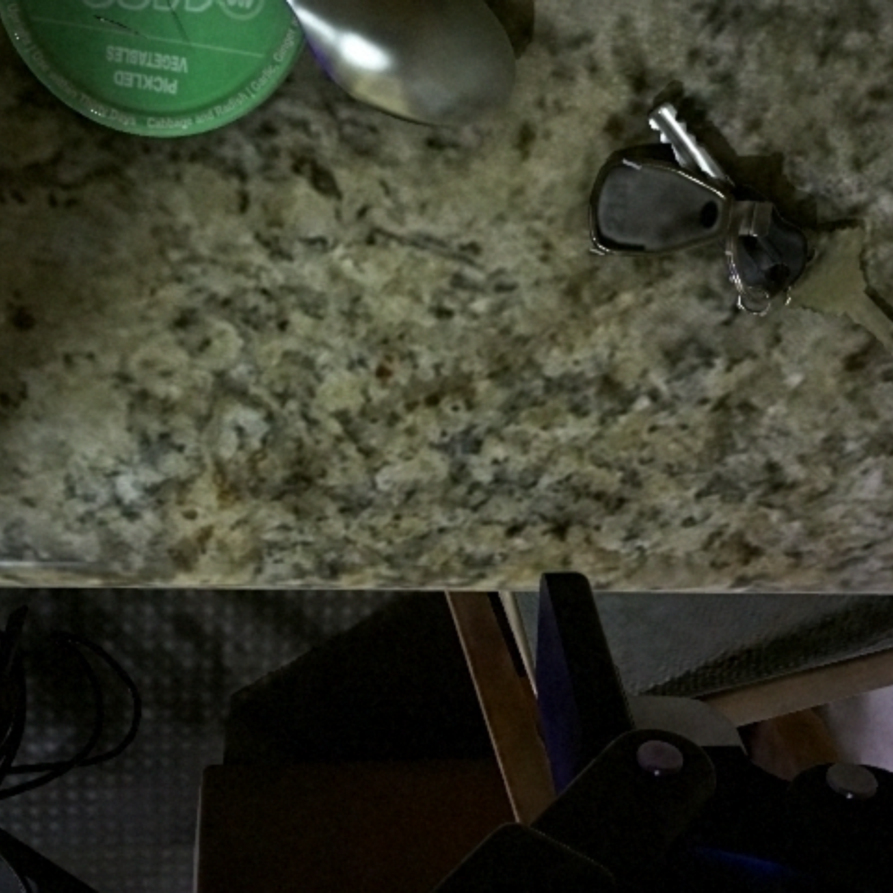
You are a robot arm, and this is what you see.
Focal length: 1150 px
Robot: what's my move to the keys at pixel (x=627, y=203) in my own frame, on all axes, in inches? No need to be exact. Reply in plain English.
3 in right, 1 in up and 6 in forward in the gripper frame.
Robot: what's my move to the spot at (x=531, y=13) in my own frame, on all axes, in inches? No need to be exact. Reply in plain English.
2 in right, 3 in up and 6 in forward in the gripper frame.
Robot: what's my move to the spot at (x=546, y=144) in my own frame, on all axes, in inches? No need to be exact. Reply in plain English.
2 in right, 2 in up and 6 in forward in the gripper frame.
